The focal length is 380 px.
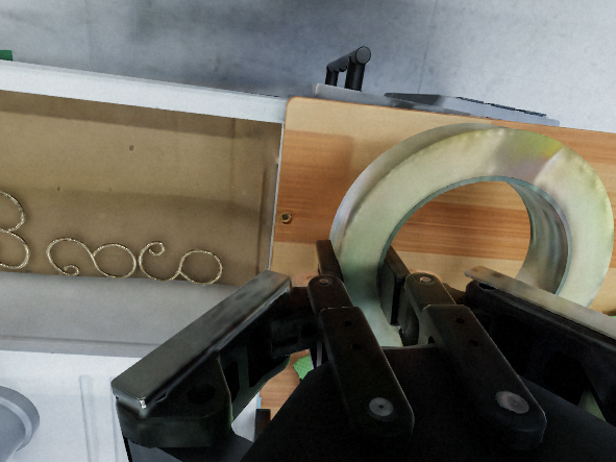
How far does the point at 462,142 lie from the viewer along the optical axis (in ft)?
0.44

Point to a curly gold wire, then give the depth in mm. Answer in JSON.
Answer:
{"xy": [179, 267], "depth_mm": 317}

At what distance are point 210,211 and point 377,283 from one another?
184mm

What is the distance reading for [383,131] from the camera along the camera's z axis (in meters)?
0.19

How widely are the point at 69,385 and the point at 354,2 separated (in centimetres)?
71.3

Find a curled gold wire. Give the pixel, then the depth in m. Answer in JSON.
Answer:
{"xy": [93, 253], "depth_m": 0.304}

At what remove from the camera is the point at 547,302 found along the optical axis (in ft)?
0.35

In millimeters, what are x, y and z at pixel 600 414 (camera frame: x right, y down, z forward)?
(67, 42, 87)

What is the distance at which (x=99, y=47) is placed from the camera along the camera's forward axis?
67.2 centimetres

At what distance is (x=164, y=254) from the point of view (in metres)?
0.32

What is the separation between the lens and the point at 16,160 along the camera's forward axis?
26.6 centimetres

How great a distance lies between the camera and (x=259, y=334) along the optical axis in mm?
116

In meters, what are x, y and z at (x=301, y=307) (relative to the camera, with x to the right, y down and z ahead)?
(-0.002, 0.024, 0.120)

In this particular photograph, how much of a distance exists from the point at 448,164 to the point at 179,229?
0.758 feet

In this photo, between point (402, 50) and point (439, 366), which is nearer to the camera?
point (439, 366)

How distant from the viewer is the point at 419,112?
0.19 metres

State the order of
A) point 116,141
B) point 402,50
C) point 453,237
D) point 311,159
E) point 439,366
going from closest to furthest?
point 439,366 < point 311,159 < point 453,237 < point 116,141 < point 402,50

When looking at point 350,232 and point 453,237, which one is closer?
point 350,232

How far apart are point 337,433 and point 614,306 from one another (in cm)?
25.5
